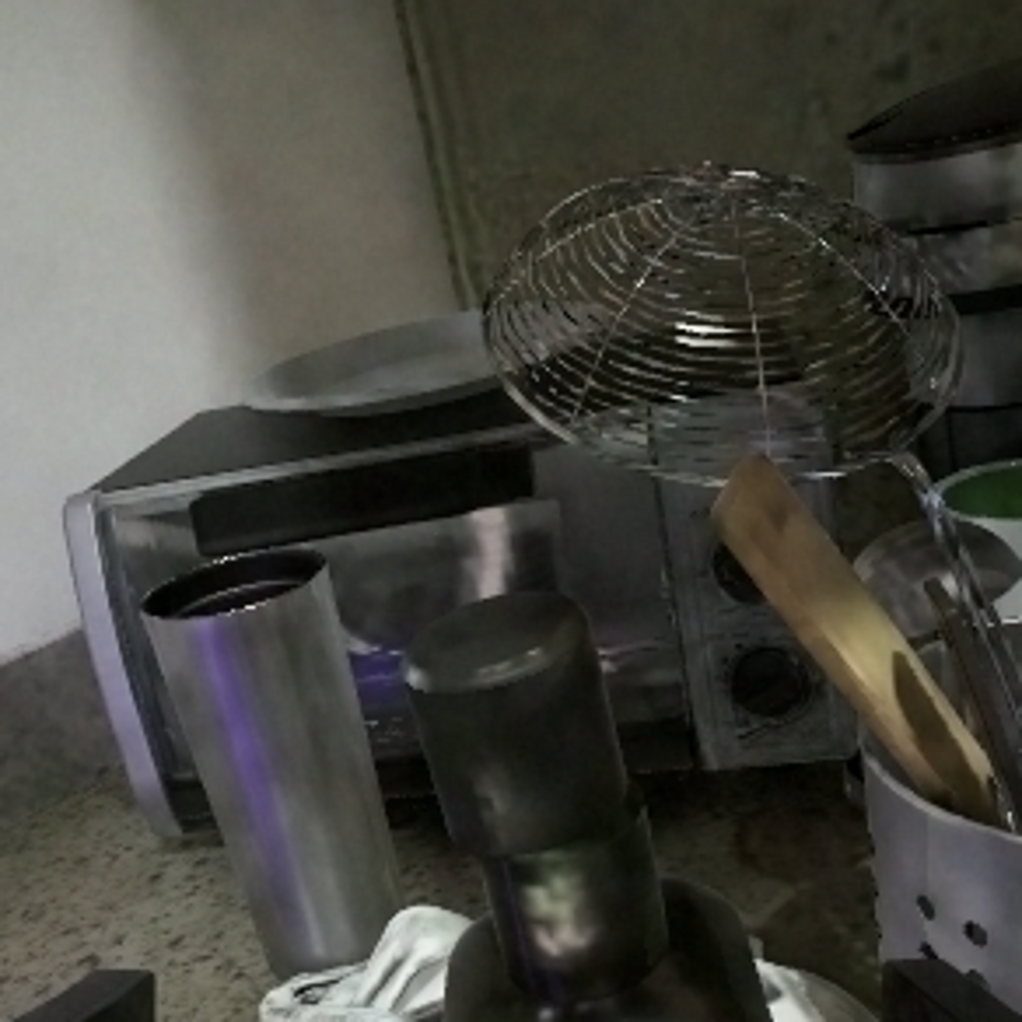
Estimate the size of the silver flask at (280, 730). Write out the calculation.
Real size ≈ 19.3 cm
Endpoints: (224, 560), (358, 962)
Apparent size = √((358 − 224)² + (962 − 560)²) = 424 px
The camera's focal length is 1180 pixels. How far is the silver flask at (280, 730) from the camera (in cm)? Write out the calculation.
Depth = focal length × real size ÷ apparent size = 1180 × 19.3 ÷ 424 = 53.7 cm
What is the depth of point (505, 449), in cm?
55.4
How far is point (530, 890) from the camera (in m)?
0.182
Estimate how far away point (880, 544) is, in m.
0.365
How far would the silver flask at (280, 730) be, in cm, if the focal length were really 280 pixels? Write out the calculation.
Depth = focal length × real size ÷ apparent size = 280 × 19.3 ÷ 424 = 12.7 cm
